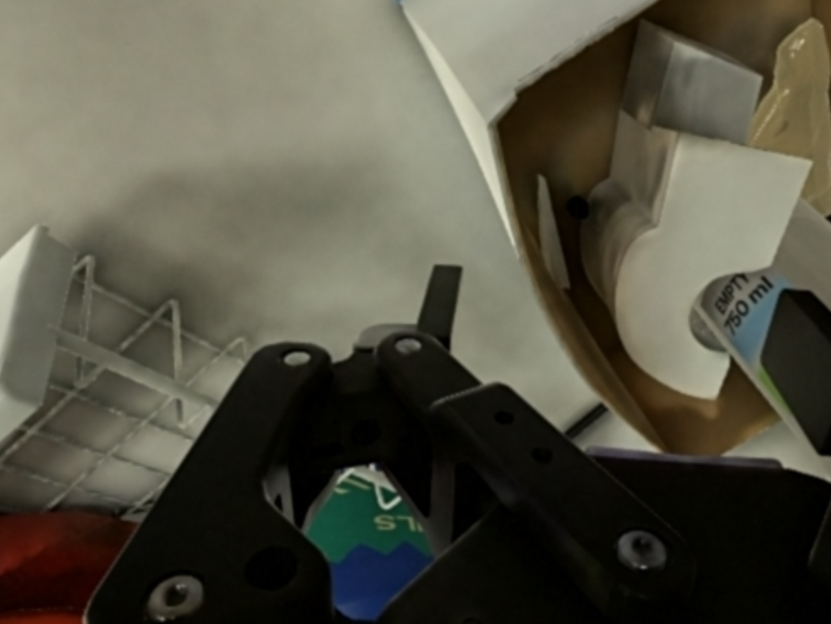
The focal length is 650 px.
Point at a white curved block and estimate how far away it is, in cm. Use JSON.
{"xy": [696, 168], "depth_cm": 28.5}
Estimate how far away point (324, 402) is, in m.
0.11
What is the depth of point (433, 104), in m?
0.33
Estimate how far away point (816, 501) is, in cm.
9.1
